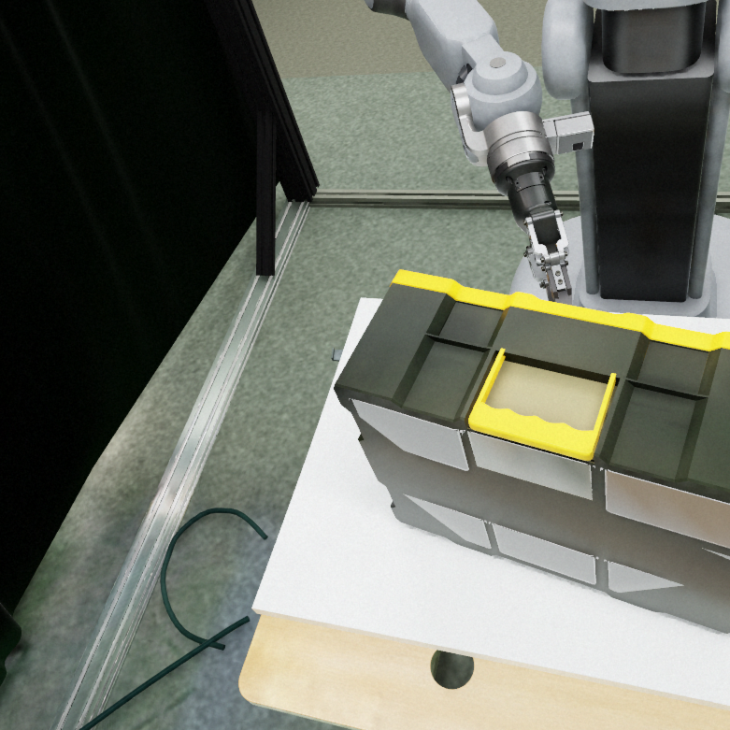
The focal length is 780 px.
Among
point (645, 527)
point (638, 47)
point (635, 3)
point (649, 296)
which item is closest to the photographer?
point (645, 527)

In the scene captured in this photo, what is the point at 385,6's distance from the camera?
1.10 metres

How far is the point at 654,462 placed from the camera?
2.057 ft

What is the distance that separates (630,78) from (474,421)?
57.7 centimetres

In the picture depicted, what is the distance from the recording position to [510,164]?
0.86 meters

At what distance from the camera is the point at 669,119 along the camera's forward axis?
3.404ft

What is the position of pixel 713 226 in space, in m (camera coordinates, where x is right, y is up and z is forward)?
(0.730, 0.289, 1.609)

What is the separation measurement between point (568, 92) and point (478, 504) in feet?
1.89

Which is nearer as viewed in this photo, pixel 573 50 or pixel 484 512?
pixel 484 512

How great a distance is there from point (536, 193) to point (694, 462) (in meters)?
0.37

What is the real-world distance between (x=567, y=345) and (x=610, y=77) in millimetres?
486

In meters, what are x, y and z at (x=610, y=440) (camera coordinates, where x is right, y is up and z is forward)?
(0.203, -0.062, 0.643)

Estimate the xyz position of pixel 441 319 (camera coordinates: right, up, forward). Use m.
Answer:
(0.076, 0.045, 0.767)

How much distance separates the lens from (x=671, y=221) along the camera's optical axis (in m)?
1.24

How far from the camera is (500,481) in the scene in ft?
2.47

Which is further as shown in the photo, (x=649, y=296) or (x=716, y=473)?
(x=649, y=296)

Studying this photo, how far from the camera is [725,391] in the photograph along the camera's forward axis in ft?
2.10

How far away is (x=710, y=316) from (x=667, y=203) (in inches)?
14.17

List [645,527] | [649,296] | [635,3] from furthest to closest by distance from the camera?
[649,296], [635,3], [645,527]

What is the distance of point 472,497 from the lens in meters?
0.81

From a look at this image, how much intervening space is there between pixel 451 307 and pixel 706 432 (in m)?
0.27

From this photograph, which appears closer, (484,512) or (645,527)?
(645,527)

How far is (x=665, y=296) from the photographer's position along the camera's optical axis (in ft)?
4.65
